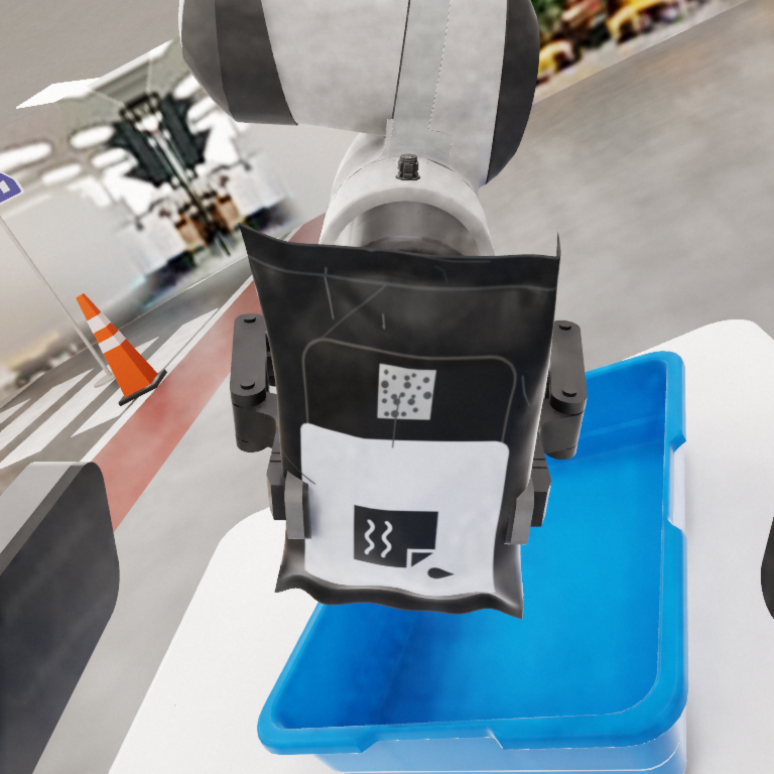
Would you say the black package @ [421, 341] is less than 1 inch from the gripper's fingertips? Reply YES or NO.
NO
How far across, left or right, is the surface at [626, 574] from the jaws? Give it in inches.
Maybe 5.8 inches right.
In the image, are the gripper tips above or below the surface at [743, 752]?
The gripper tips appear above the surface at [743, 752] in the image.
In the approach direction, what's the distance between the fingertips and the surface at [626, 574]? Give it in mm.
The surface at [626, 574] is 296 millimetres ahead.
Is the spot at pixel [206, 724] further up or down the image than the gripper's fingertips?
In the image, the spot at pixel [206, 724] appears further down.
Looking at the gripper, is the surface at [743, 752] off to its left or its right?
Looks like right.
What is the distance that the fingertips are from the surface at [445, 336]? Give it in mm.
Something like 83 millimetres.
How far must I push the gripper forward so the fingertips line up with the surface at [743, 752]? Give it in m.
The surface at [743, 752]: 0.160 metres.
